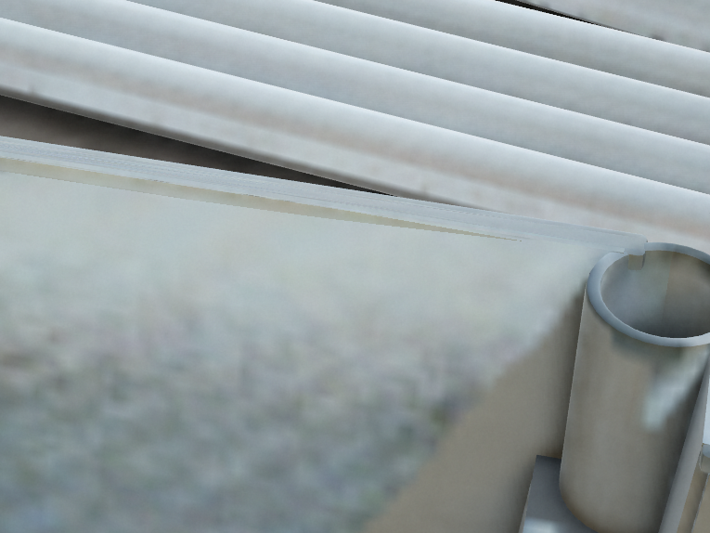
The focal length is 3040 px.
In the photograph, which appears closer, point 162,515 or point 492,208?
point 162,515

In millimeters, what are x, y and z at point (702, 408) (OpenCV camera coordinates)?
(38, 15, 332)

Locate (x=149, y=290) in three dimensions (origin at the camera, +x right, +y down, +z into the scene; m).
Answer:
(-0.024, 0.003, 0.360)

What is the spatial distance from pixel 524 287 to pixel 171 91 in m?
0.22

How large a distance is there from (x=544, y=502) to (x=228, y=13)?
0.24 meters

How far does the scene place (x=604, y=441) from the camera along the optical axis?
13.62 inches

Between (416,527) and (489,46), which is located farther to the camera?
(489,46)

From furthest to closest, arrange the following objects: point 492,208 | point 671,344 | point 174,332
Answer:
point 492,208 > point 174,332 > point 671,344

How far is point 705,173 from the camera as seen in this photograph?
55.5 centimetres

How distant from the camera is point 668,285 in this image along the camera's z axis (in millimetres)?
350

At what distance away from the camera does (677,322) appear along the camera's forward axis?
0.35 m

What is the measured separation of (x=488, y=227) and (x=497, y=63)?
0.23 metres

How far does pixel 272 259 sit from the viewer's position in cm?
35.4

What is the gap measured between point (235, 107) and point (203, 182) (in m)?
0.21

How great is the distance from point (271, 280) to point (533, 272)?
31 millimetres

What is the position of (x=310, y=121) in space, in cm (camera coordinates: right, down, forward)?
(-0.8, -2.7, 55.9)

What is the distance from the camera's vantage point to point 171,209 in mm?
353

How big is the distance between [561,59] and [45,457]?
9.06 inches

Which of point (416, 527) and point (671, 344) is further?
point (416, 527)

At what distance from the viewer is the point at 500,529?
37.1 cm

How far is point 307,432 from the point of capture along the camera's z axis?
36.8 centimetres

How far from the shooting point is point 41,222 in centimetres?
35.7

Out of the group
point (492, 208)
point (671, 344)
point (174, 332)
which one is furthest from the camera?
point (492, 208)
